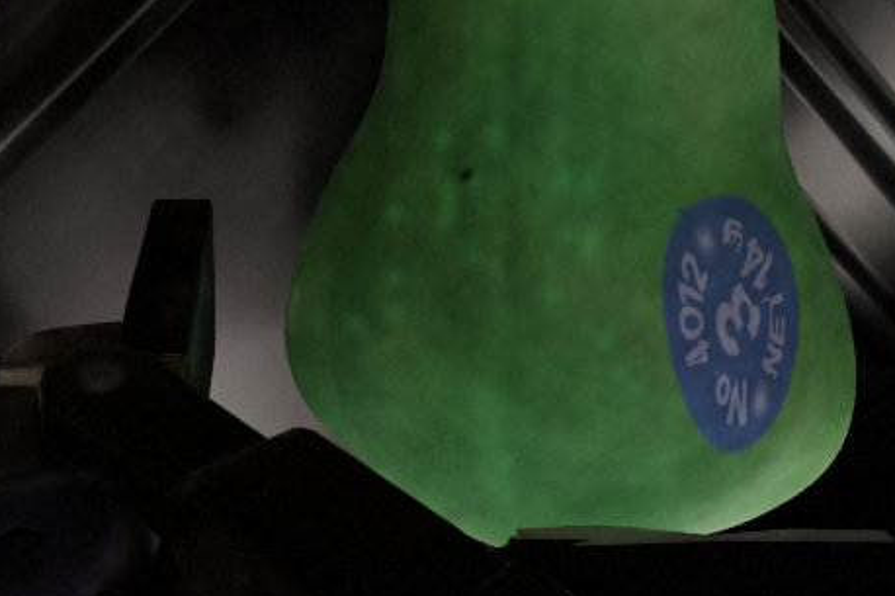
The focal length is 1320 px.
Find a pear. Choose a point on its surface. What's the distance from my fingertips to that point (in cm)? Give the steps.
Where the fingertips would meet: at (542, 232), depth ~ 17.4 cm
Pear: at (595, 157), depth ~ 13.5 cm
Ahead = object depth - fingertip depth = 13.5 - 17.4 = -3.9 cm
Right of the fingertips ~ -0.2 cm
Down from the fingertips ~ -0.7 cm
Distance = sqrt(ahead**2 + right**2 + down**2) = sqrt((-3.9)**2 + (-0.2)**2 + (-0.7)**2) = 4.0 cm
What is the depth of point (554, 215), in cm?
13.2
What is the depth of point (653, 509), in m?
0.134
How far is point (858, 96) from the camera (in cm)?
18.4
